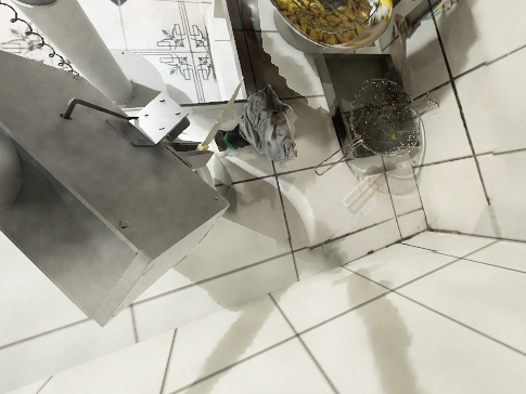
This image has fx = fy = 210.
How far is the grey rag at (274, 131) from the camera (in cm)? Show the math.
Real span ≈ 29.6 cm
Endpoints: (247, 101), (297, 155)
Span in the image = √((297 - 247)² + (155 - 101)²) = 74 px
Depth = focal length × real span / span in the image = 210 × 29.6 / 74 = 84.0 cm
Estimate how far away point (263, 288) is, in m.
0.751
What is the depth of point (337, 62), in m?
0.987
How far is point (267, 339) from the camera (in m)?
0.525
